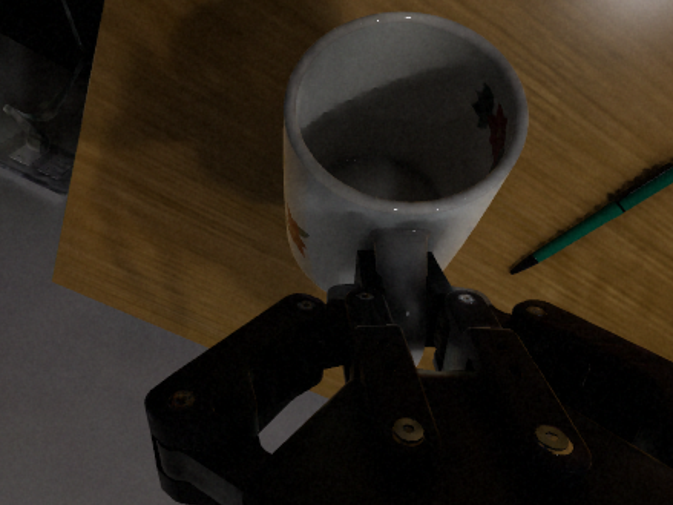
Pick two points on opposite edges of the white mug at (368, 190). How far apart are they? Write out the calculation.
Actual size ≈ 12.7 cm
Edge pixels: (321, 288), (451, 20)
Apparent size = √((451 − 321)² + (288 − 20)²) = 298 px
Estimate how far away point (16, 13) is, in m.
0.976
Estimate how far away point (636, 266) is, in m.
0.335
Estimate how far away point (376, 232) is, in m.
0.150
